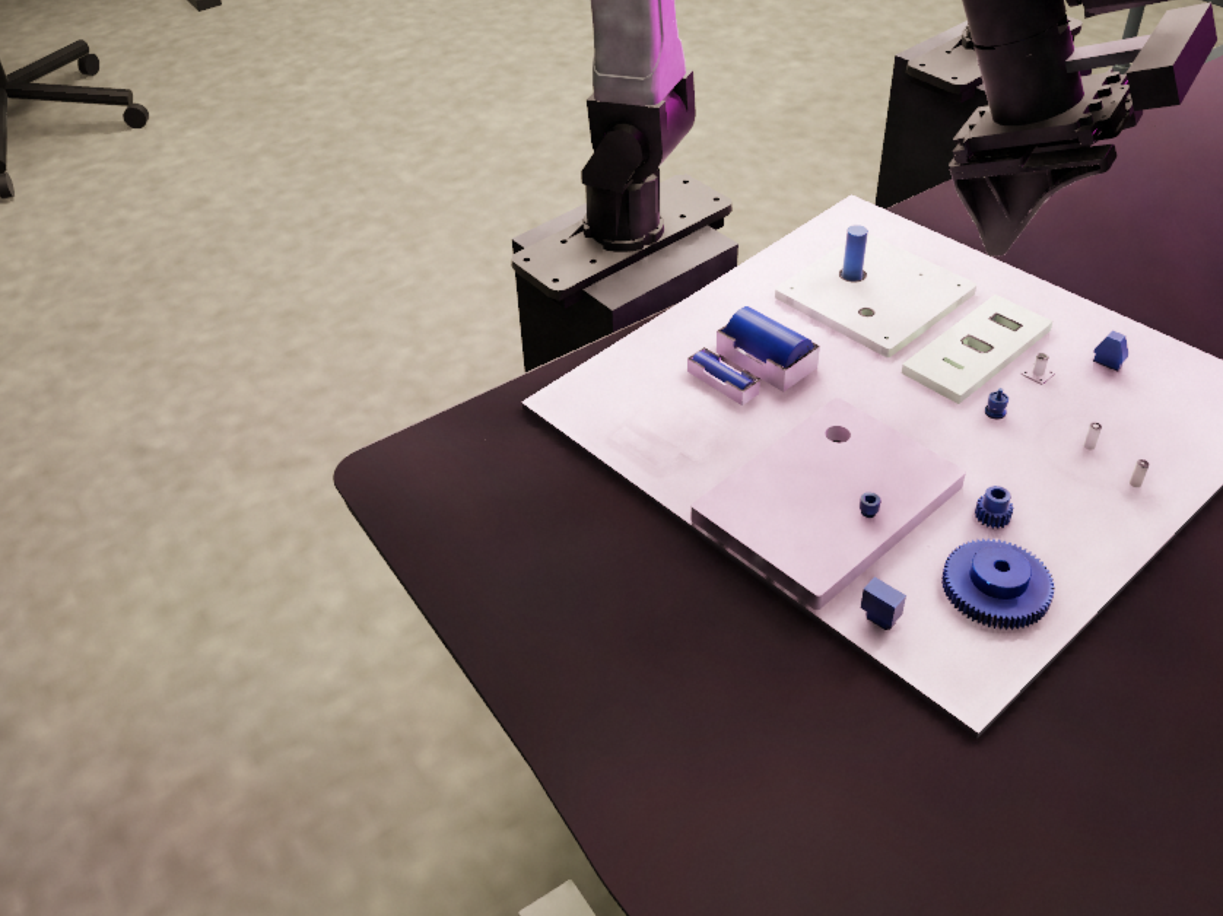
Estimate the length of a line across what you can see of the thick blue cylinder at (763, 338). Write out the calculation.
Real size ≈ 5.9 cm
Endpoints: (729, 320), (799, 357)
Size in pixels = √((799 - 729)² + (357 - 320)²) = 79 px
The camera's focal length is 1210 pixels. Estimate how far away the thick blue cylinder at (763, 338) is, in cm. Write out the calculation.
Distance = focal length × real size / size in pixels = 1210 × 5.9 / 79 = 90.4 cm
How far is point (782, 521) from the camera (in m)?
0.77
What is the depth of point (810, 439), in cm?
81.9
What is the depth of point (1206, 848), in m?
0.61
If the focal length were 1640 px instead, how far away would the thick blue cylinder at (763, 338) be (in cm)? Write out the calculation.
Distance = focal length × real size / size in pixels = 1640 × 5.9 / 79 = 122.5 cm
